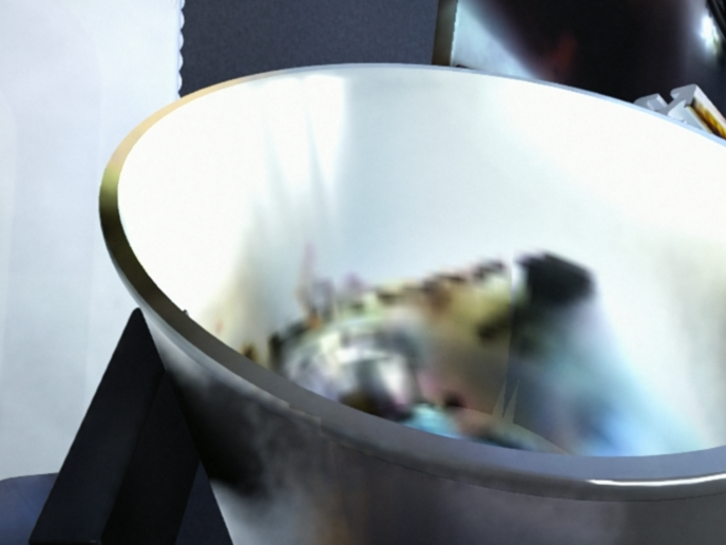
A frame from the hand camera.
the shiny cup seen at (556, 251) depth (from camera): 122 millimetres
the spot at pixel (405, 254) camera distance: 134 millimetres
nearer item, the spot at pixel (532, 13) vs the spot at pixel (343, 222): The spot at pixel (343, 222)
